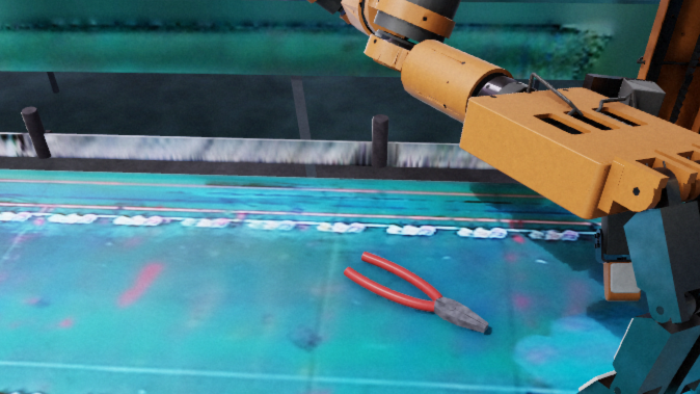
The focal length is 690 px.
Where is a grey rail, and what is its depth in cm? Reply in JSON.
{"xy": [139, 143], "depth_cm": 89.0}
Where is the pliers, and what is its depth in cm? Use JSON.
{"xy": [449, 313], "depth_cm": 64.5}
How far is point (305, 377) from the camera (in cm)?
60.8
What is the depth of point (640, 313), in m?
0.656
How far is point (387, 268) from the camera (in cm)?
69.7
